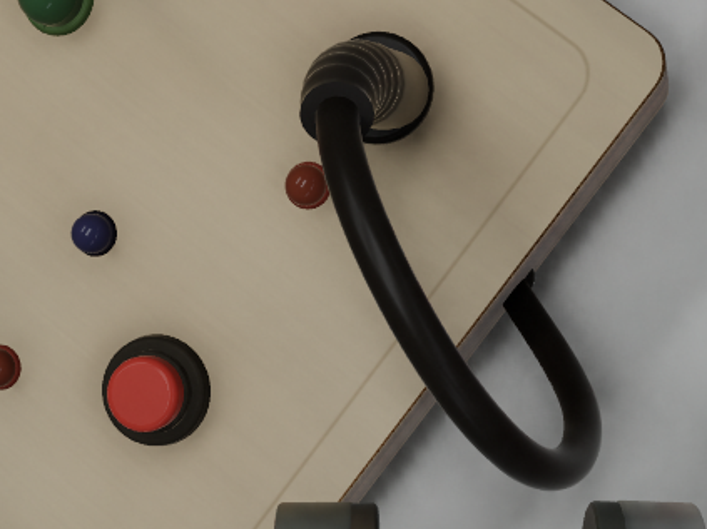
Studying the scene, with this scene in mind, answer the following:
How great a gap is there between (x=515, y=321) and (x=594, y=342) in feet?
0.061

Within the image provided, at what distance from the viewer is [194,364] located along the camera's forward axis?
0.182 m

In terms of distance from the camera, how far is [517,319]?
188mm

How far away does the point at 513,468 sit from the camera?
0.463ft

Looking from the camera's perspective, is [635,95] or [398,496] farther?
[398,496]

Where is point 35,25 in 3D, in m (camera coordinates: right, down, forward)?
(-0.042, -0.031, 0.187)

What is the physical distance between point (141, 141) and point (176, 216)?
0.011 m

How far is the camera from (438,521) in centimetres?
20.7

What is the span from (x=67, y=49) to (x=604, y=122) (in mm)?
70

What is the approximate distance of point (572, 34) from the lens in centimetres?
17.2

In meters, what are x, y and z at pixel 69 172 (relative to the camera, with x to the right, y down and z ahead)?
(-0.037, -0.012, 0.188)

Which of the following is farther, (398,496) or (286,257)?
(398,496)

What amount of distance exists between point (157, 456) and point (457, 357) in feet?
0.209

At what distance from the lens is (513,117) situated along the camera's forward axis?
0.572ft

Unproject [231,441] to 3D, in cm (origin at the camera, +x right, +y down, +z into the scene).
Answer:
(-1.6, 2.3, 18.3)

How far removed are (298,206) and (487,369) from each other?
0.042 meters

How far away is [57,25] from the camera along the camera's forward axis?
0.186m

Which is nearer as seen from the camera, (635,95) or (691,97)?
(635,95)

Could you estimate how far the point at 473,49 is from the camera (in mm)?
175

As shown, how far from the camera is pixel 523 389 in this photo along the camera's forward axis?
203 mm

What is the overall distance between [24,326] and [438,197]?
0.058 metres
